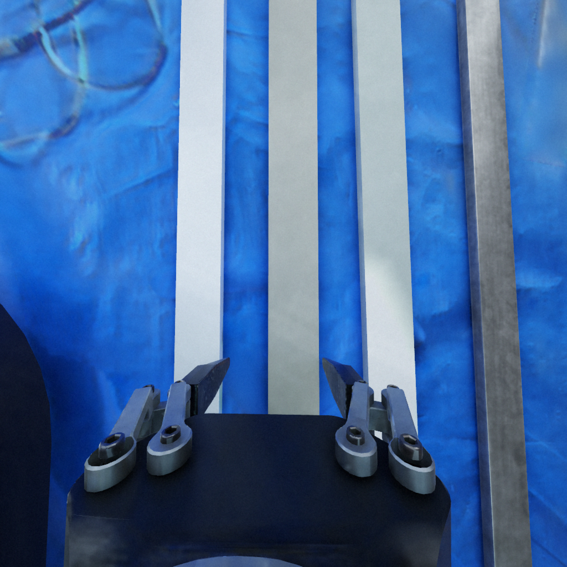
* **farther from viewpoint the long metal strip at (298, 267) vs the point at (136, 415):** long metal strip at (298, 267)
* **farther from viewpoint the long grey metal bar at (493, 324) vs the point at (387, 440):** long grey metal bar at (493, 324)
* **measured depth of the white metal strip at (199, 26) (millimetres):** 205
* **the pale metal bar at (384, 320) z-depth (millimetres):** 191
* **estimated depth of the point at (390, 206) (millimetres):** 195
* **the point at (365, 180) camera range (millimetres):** 196
